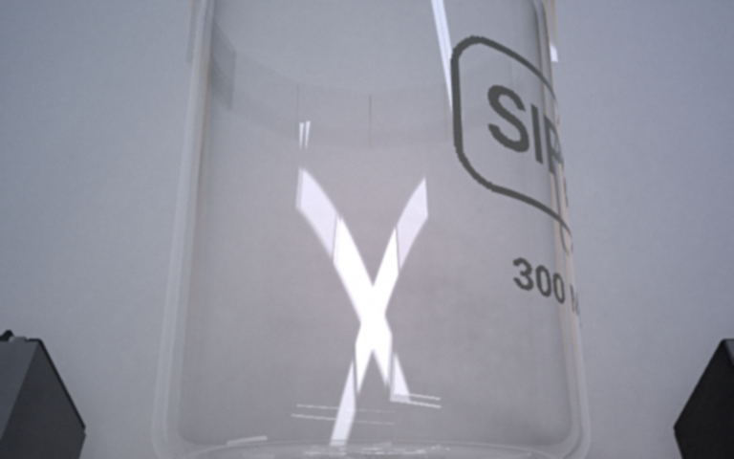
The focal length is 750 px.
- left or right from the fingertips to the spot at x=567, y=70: right
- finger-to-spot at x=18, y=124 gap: 0.114 m
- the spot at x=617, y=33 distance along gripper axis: 0.093 m
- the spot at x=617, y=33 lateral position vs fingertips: 0.067 m to the right
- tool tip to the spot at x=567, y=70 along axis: 0.081 m
